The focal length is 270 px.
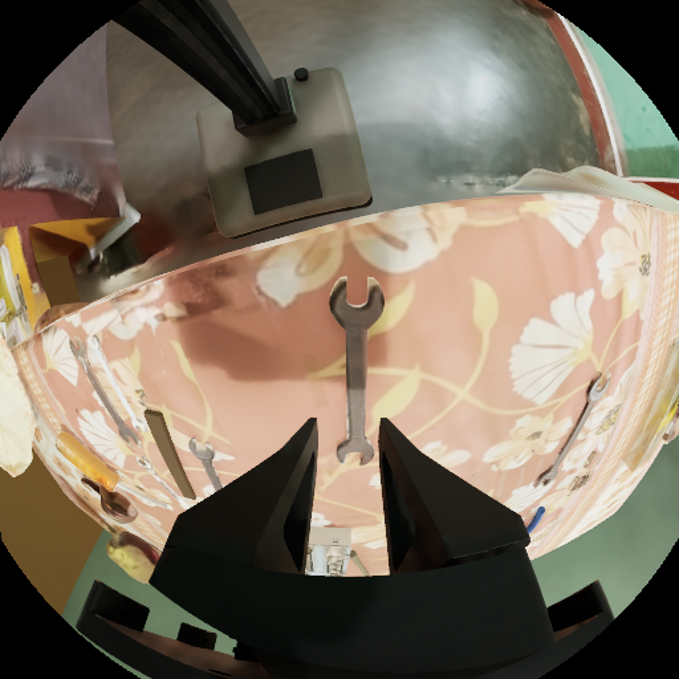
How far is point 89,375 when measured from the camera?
151mm

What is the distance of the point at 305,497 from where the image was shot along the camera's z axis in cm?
8.9

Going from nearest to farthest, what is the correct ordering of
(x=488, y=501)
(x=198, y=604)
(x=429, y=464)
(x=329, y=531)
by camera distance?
(x=198, y=604) < (x=488, y=501) < (x=429, y=464) < (x=329, y=531)

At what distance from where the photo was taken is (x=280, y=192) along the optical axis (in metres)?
0.657

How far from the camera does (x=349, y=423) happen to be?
155 millimetres

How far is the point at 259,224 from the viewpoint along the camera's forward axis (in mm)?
713

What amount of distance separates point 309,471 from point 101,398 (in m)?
0.196

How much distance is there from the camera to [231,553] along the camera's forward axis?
3.4 cm

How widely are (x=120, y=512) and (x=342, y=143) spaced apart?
0.902 metres

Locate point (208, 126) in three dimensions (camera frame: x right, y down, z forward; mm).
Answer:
(-390, -635, 565)

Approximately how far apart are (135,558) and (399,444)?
56.4 centimetres

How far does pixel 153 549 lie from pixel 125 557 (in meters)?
0.064

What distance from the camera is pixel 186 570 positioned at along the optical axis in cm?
2.9

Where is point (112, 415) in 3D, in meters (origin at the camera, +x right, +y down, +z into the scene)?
(-0.193, 0.065, 0.167)

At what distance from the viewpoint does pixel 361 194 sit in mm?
666

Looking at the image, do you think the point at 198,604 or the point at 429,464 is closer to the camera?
the point at 198,604

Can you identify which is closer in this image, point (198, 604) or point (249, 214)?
point (198, 604)
